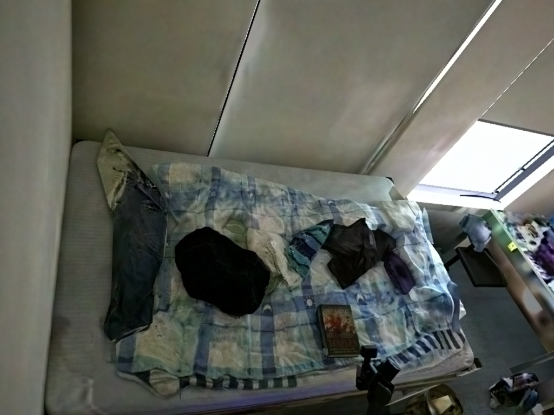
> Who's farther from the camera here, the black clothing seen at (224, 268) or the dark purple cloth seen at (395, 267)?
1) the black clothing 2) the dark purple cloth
2
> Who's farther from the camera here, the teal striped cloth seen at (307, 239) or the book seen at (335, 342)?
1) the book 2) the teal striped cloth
2
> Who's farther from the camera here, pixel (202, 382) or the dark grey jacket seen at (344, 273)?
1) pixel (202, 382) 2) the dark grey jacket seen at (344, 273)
2
